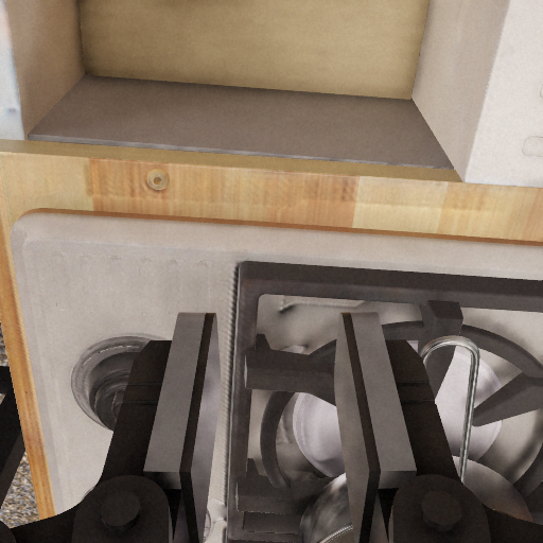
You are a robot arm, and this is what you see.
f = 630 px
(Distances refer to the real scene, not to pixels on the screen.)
Next, the distance between the point at [436, 416] and the point at [425, 288]. -> about 4.2 inches
Next, the distance between the point at [30, 448] and the point at [469, 206]. -> about 8.2 inches
Next, the distance between the point at [5, 5] and the point at [71, 465]. -> about 6.9 inches
